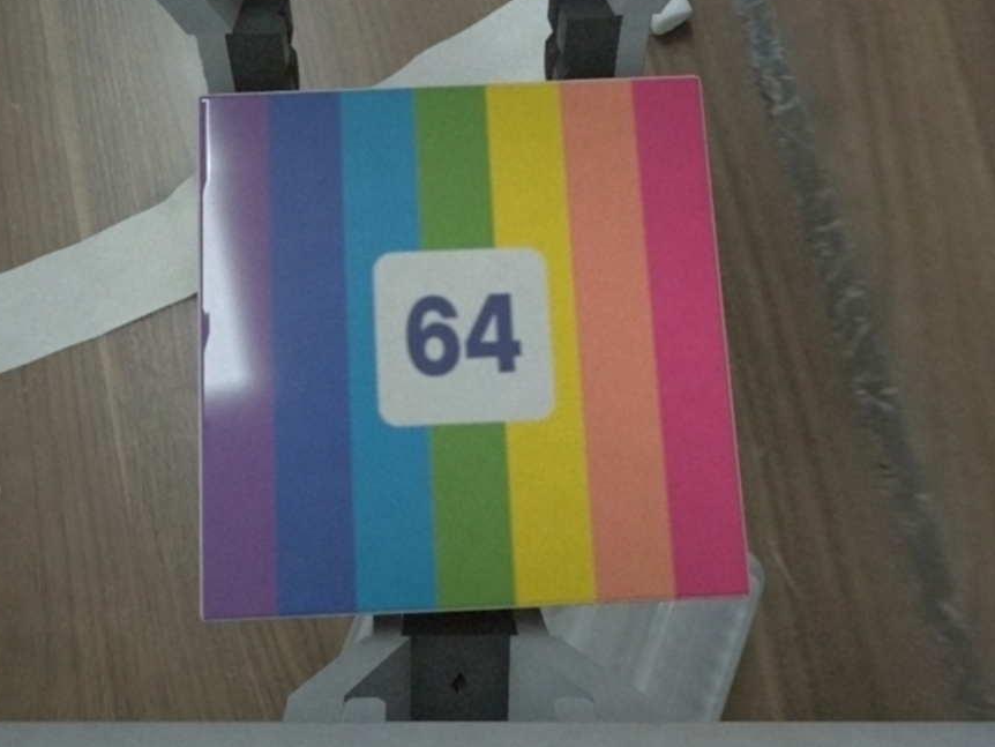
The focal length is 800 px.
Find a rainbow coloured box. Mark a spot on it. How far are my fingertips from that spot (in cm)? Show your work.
Where the fingertips would meet: at (453, 620), depth ≈ 14.9 cm
Rainbow coloured box: at (462, 393), depth ≈ 12.3 cm
Ahead = object depth − fingertip depth = 12.3 − 14.9 = -2.6 cm
Right of the fingertips ≈ 0.0 cm
Down from the fingertips ≈ -4.5 cm
Straight-line distance = √(ahead² + right² + down²) = √((-2.6)² + 0.0² + (-4.5)²) = 5.2 cm
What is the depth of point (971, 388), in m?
0.393
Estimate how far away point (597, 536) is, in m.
0.120
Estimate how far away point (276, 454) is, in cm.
12.2
